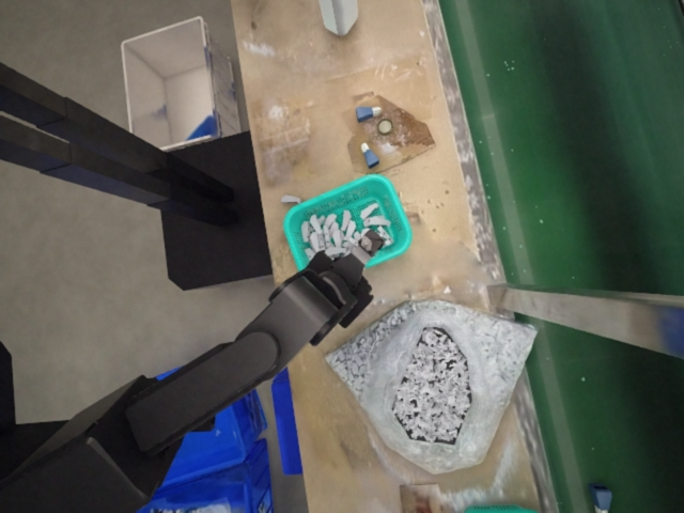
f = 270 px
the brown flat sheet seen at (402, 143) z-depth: 21.4 inches
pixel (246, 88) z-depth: 23.9 inches
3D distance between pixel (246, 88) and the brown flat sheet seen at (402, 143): 14.7 inches
